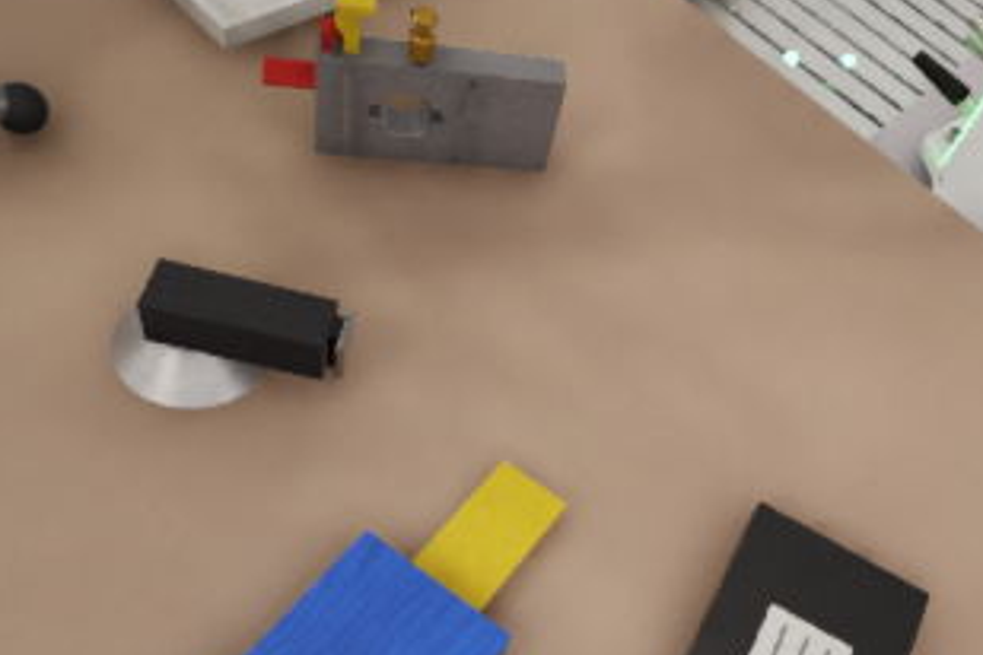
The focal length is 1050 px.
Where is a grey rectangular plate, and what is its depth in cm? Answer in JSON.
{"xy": [459, 122], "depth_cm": 46.5}
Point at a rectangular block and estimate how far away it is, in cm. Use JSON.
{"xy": [354, 643], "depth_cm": 33.6}
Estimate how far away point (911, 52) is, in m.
0.858
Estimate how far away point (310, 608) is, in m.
0.338
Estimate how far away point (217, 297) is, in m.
0.375
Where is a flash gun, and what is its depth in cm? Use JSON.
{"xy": [179, 354], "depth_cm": 38.3}
